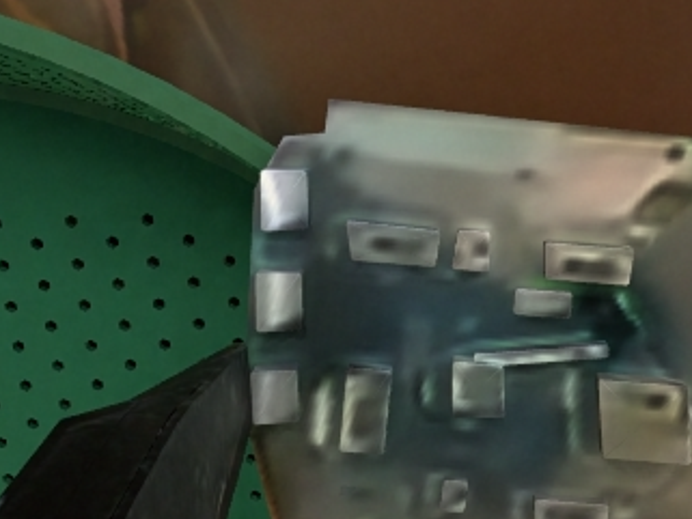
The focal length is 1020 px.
Let me know how far beyond the spot at pixel [106, 440] the spot at pixel [147, 190] sits along the viewing direction.
approximately 105 millimeters
What's the depth of the spot at pixel [395, 31] in this frame?
approximately 192 millimeters
Determine whether the spot at pixel [501, 352] or the spot at pixel [677, 78] is closer to the camera.
the spot at pixel [501, 352]
